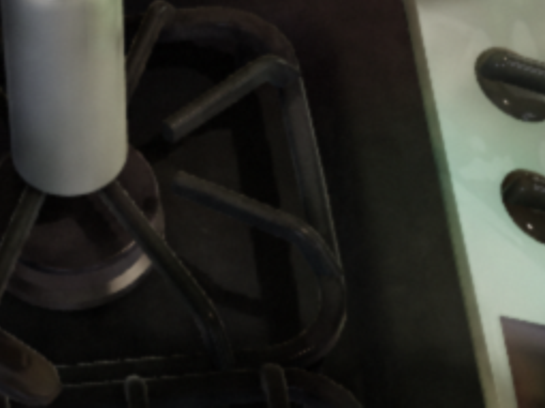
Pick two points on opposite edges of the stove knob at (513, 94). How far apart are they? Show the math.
Actual size ≈ 3.1 cm
Opposite edges: (506, 115), (527, 57)
Size in the image = √((527 − 506)² + (115 − 57)²) = 62 px
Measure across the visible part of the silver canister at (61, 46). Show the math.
Actual size ≈ 5.3 cm
Opposite edges: (4, 48), (123, 44)
Size in the image = √((123 − 4)² + (48 − 44)²) = 119 px
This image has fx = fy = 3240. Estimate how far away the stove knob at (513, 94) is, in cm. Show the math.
Distance = focal length × actual size ÷ size in the image = 3240 × 3.1 ÷ 62 = 162.0 cm
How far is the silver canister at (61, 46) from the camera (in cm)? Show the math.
Distance = focal length × actual size ÷ size in the image = 3240 × 5.3 ÷ 119 = 144.3 cm
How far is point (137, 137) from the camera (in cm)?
160.1
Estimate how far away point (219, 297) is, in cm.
153.2
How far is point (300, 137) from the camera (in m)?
1.539
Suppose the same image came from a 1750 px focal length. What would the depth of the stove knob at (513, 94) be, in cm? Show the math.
Distance = focal length × actual size ÷ size in the image = 1750 × 3.1 ÷ 62 = 87.5 cm
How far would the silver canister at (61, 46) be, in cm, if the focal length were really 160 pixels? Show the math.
Distance = focal length × actual size ÷ size in the image = 160 × 5.3 ÷ 119 = 7.1 cm
